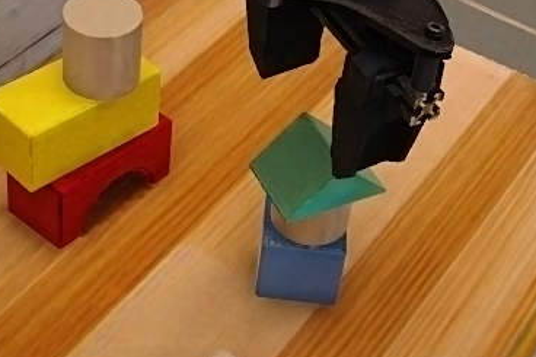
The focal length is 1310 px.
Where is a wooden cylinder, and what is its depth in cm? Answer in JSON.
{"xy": [108, 66], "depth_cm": 46.4}
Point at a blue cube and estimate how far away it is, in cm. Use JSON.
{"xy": [316, 277], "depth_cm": 48.0}
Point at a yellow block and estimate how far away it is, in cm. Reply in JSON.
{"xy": [56, 126], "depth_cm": 46.3}
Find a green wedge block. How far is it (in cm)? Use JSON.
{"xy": [296, 169], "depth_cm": 44.3}
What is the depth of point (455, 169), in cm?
55.8
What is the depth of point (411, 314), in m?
0.49
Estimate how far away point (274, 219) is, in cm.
47.5
